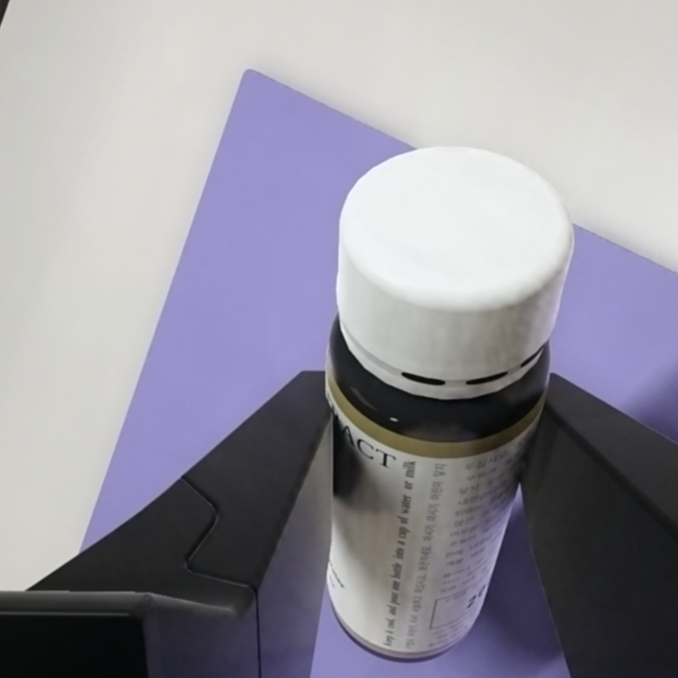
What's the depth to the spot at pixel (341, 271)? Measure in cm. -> about 8.2 centimetres
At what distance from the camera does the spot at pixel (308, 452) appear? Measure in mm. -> about 83 millimetres
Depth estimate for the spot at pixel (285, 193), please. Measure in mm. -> about 195 millimetres
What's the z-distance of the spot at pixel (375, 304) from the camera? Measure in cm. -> about 7.8 centimetres
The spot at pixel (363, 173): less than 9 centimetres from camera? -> no
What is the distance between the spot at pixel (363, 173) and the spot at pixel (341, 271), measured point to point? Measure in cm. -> about 10.2 centimetres
